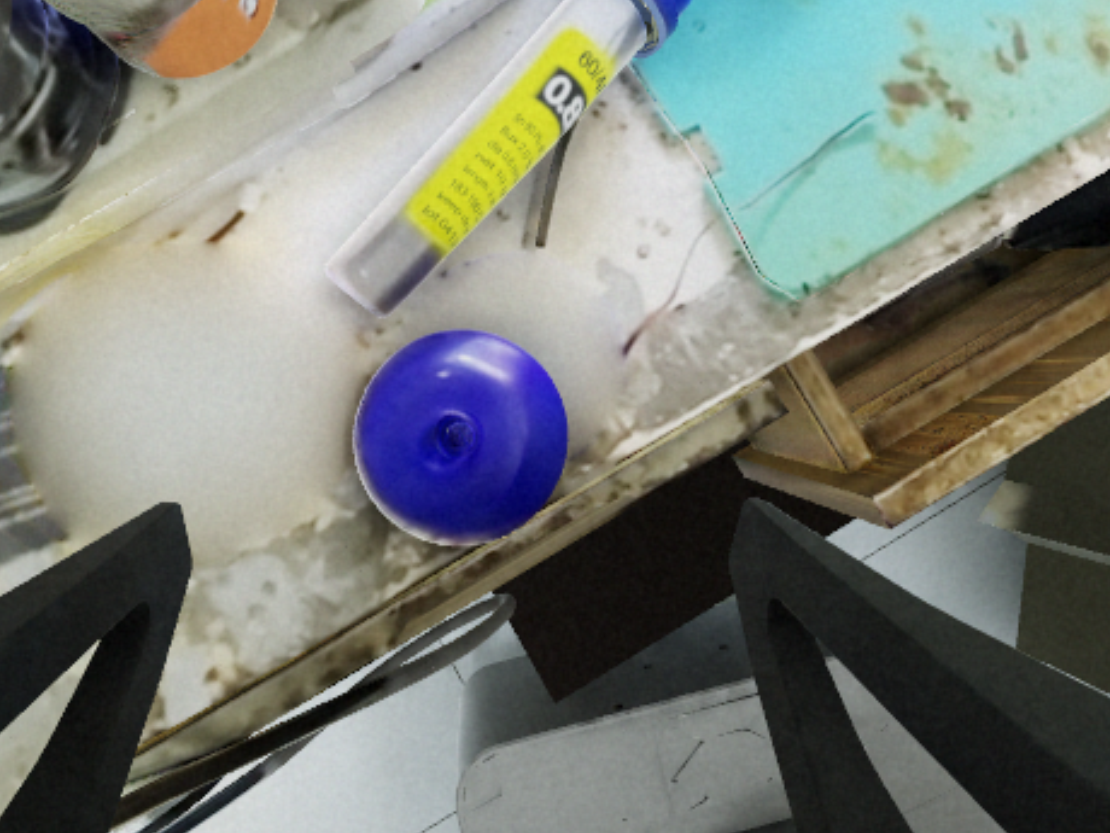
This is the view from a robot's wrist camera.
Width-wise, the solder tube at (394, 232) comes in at 0.019 m.
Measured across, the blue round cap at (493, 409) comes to 0.048 m.
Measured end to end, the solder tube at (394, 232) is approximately 0.086 m.
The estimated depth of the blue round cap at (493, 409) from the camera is 0.153 m.
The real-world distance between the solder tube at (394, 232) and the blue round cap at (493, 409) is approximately 0.044 m.
